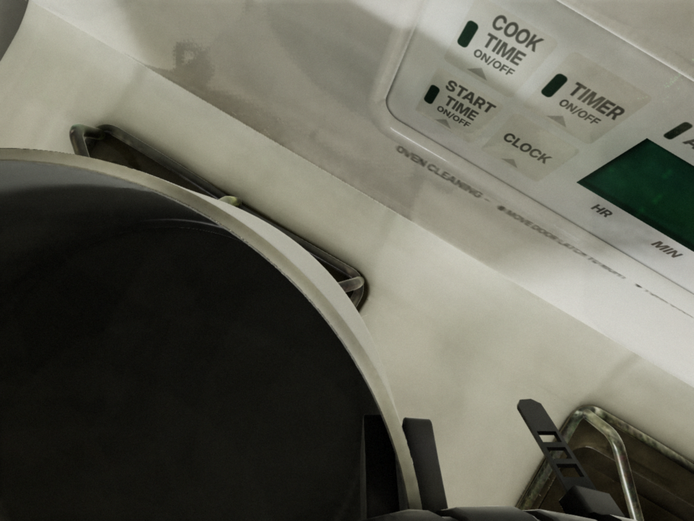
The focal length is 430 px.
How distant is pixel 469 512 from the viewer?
0.229ft

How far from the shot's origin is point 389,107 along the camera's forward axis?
0.394 feet

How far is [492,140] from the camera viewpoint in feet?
0.366

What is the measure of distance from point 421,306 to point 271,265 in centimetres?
16.9

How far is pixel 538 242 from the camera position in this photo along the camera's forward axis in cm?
13.6

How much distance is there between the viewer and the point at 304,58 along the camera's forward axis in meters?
0.116

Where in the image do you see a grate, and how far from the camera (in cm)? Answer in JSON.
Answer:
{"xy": [629, 494], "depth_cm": 27.3}

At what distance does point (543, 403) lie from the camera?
308mm

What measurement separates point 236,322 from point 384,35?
0.362ft

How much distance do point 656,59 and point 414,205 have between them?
8.7cm

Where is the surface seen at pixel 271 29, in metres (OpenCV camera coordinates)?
(-0.019, -0.060, 0.113)

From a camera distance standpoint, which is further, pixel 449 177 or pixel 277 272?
pixel 277 272

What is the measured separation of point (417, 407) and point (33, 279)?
241 mm

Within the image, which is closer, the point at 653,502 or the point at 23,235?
the point at 23,235

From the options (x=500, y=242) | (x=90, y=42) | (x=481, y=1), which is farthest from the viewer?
(x=90, y=42)

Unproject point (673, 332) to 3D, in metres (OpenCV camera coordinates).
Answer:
(0.107, 0.024, 0.143)

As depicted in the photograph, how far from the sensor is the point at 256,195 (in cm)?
30.5

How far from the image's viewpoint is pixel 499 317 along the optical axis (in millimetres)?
307
